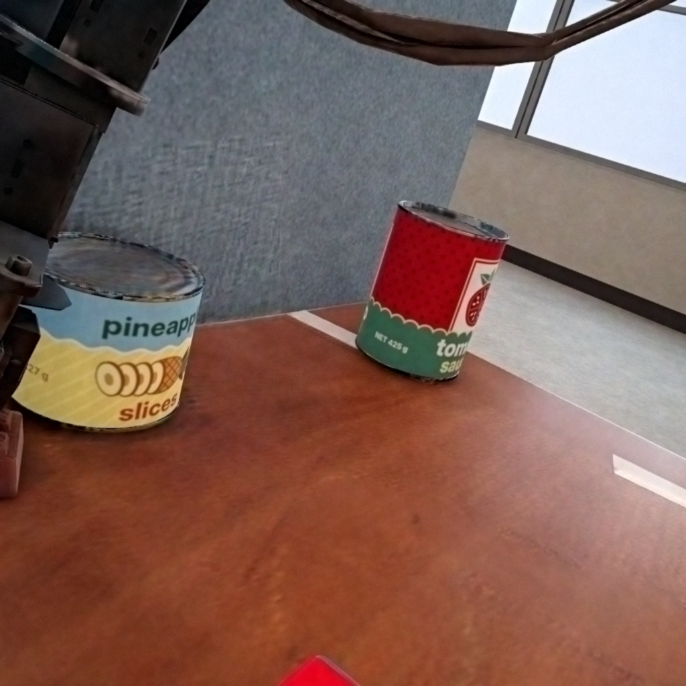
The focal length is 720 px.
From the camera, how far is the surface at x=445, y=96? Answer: approximately 46.8 cm
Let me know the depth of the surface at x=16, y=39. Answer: approximately 16.2 cm
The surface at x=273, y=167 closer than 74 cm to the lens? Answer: yes
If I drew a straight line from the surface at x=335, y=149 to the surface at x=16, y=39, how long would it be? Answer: approximately 25.3 cm
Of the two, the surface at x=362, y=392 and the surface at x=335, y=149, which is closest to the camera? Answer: the surface at x=362, y=392
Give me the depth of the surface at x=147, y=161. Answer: approximately 30.5 cm
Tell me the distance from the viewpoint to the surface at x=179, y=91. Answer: approximately 30.3 cm
